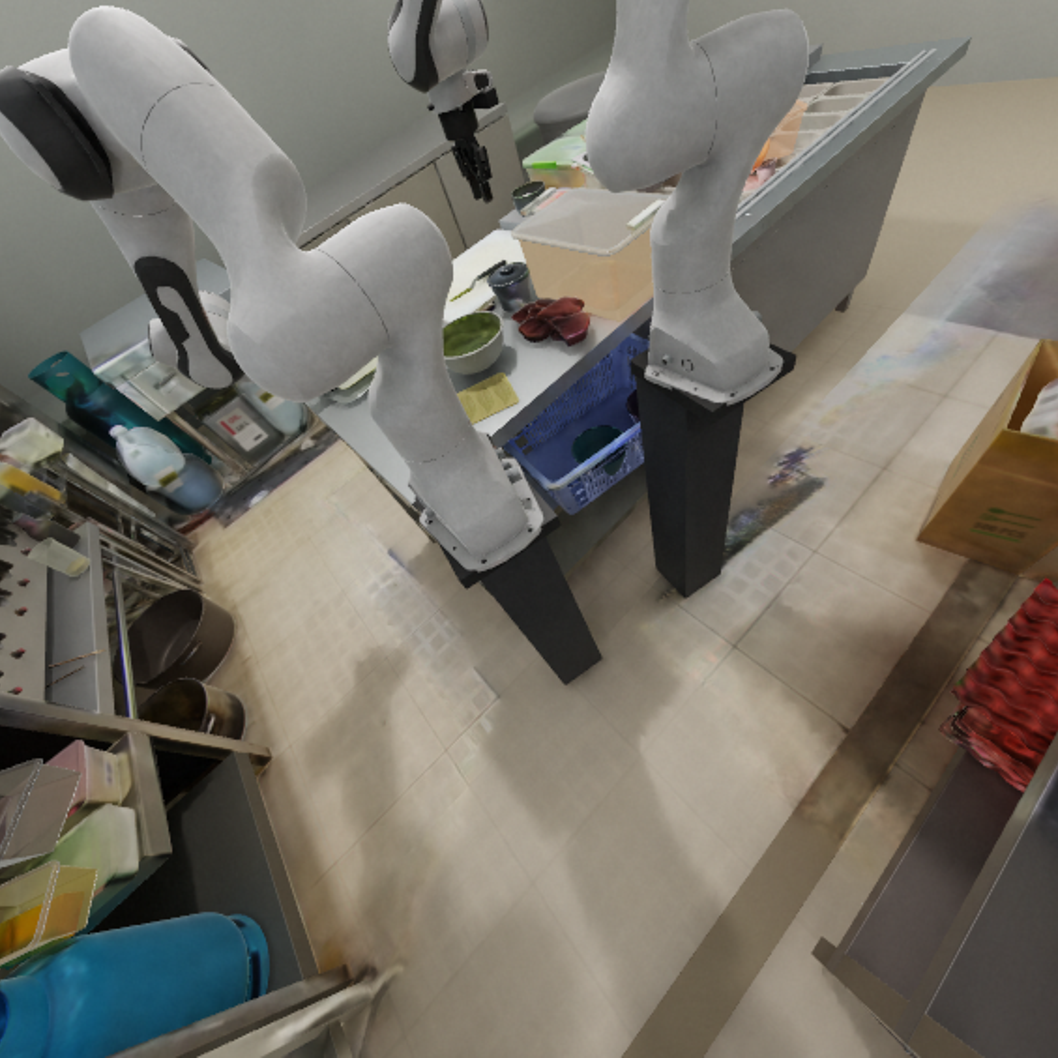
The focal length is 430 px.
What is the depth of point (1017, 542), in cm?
108.4
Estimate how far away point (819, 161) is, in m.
1.060
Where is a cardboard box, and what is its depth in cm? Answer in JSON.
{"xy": [1010, 521], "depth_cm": 105.8}
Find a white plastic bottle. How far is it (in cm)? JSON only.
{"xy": [137, 446], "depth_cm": 207.1}
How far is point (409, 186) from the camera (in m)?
2.239
